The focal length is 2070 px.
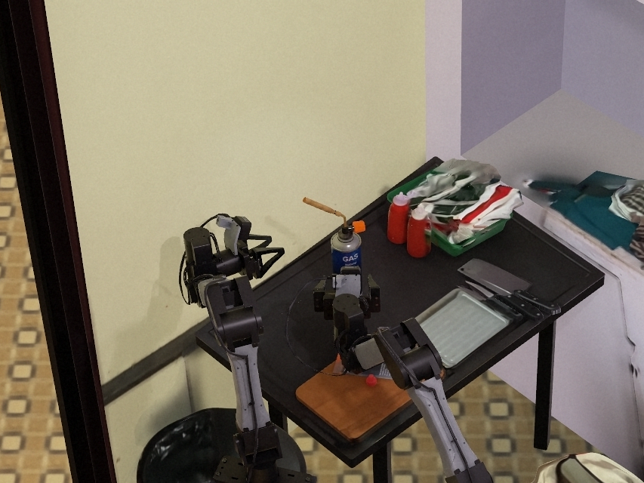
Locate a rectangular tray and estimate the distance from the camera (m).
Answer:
[470,324], 4.630 m

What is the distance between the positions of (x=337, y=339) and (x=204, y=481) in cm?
72.4

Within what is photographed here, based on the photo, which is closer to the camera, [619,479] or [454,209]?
[619,479]

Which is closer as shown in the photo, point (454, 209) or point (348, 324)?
point (348, 324)

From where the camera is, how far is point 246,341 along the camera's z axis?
13.613 feet

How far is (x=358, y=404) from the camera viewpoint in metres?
4.452

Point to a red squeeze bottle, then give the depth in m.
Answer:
(420, 230), 4.732 m

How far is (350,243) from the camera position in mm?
4565

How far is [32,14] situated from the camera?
367.9 cm

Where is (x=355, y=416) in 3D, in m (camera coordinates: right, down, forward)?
(0.073, 0.375, 4.427)

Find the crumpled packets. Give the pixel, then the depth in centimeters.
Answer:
(437, 192), 482.3 centimeters

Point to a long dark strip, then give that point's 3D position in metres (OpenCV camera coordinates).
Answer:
(75, 347), at (-0.512, 0.221, 4.311)

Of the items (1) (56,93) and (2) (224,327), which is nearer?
(1) (56,93)

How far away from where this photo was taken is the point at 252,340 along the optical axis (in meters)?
4.131

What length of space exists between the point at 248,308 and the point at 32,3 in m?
0.815

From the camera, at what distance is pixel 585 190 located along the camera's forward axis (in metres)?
4.894

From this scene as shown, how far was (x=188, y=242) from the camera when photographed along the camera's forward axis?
14.322 ft

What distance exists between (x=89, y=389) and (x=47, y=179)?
589 mm

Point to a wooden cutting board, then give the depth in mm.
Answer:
(354,401), 4460 mm

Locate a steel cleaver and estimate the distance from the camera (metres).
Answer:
[508,283], 4.717 metres

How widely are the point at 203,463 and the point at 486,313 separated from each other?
781 mm

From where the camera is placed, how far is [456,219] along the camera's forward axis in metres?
4.737

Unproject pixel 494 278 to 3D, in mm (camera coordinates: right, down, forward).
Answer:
(395, 84, 4732)
